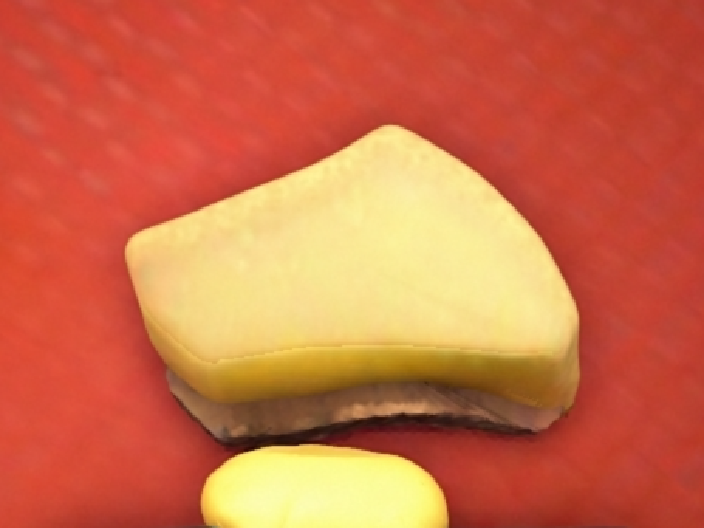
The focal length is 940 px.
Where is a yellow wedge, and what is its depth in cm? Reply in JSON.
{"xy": [420, 285], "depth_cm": 13.0}
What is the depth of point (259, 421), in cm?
14.6
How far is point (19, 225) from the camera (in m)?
0.157
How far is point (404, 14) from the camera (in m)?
0.163
